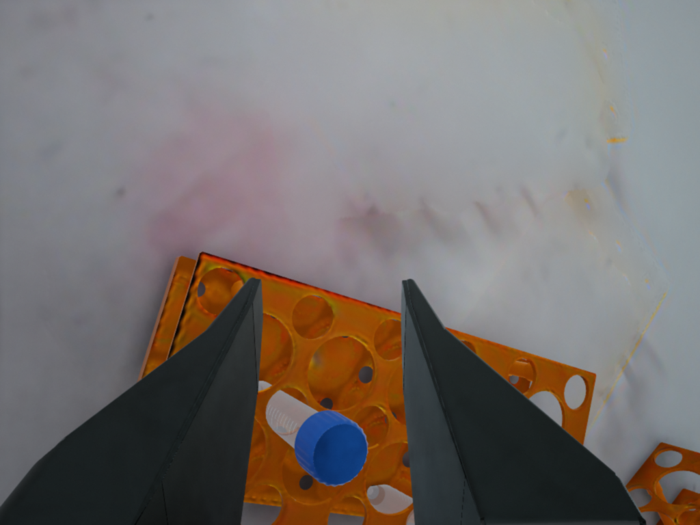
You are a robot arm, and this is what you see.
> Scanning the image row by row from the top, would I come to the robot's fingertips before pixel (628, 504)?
Yes.
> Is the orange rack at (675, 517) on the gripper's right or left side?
right
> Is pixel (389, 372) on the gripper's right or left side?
right
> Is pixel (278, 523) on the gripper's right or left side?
left
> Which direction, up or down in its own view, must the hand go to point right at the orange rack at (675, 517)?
down
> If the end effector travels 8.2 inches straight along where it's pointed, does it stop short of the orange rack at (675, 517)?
No.
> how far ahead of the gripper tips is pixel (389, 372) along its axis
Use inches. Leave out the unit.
3.0
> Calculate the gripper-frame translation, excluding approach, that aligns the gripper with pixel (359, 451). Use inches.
right by 0.3, down by 2.1
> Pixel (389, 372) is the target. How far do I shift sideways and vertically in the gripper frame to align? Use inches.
right by 0.8, down by 2.5
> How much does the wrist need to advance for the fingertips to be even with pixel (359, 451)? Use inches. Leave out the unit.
0.5
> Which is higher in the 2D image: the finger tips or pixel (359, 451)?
The finger tips.
